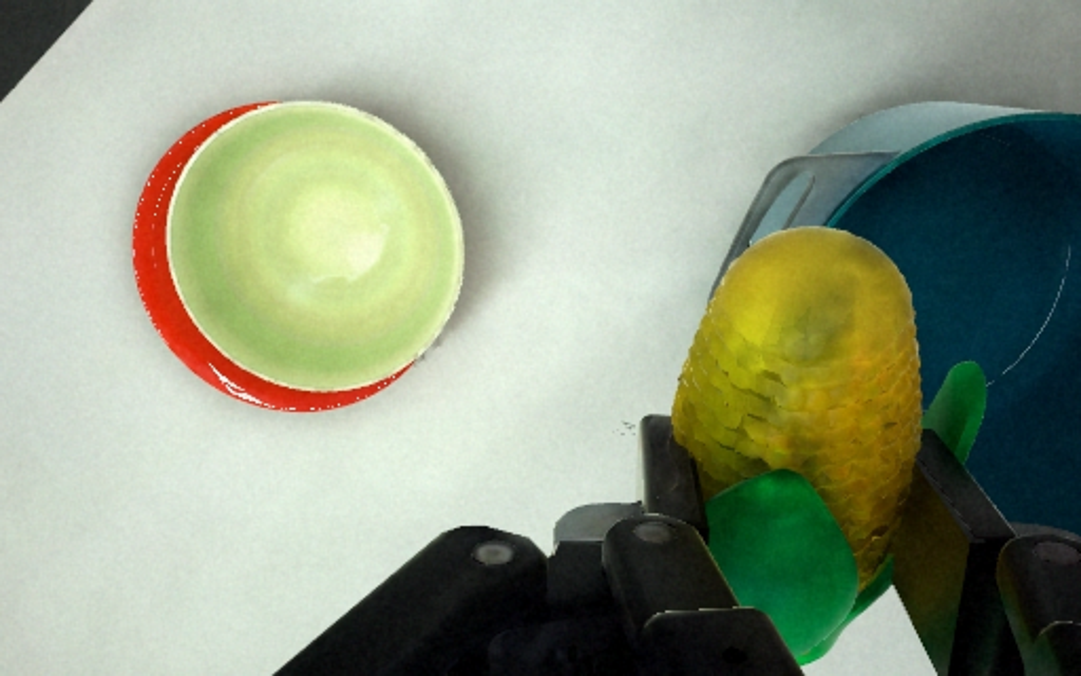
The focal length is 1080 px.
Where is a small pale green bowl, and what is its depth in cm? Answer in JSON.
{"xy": [324, 231], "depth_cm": 32.7}
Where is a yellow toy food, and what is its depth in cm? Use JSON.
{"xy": [813, 522], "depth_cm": 13.9}
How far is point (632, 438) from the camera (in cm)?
35.3
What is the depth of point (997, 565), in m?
0.13
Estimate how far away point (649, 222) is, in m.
0.33
